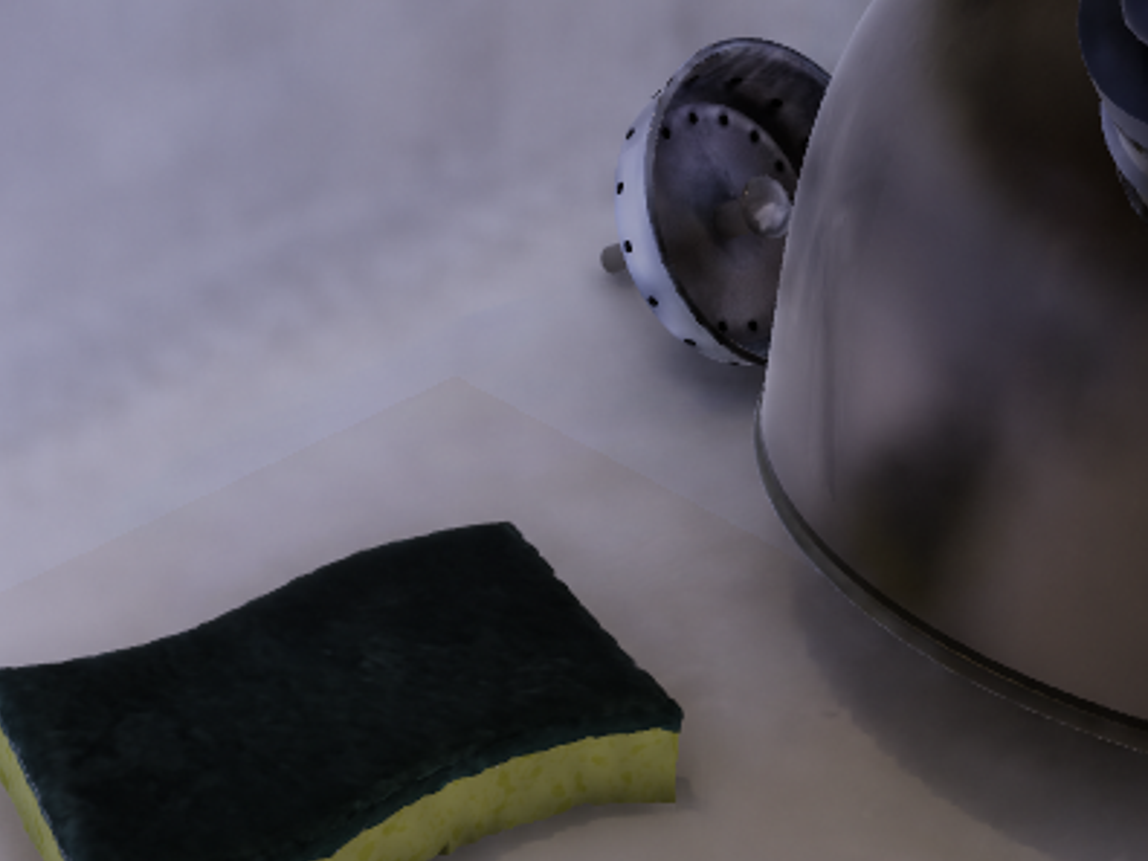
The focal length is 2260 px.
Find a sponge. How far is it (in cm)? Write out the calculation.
Location: (473, 703)
Edge pixels: (32, 842), (625, 653)
Span in the image = √((625 - 32)² + (842 - 653)²) = 622 px
Physical span ≈ 11.3 cm
Depth = focal length × physical span / span in the image = 2260 × 11.3 / 622 = 41.1 cm
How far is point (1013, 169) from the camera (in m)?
0.363
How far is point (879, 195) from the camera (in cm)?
38.9
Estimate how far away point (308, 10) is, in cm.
55.4
